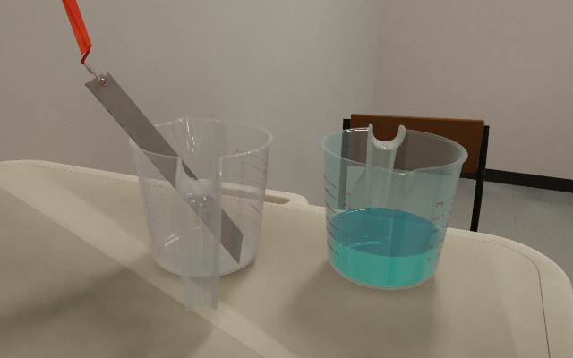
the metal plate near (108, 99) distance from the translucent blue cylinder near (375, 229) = 0.181 m
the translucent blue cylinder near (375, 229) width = 0.079 m
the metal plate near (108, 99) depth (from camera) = 0.343 m
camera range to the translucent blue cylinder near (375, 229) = 0.332 m
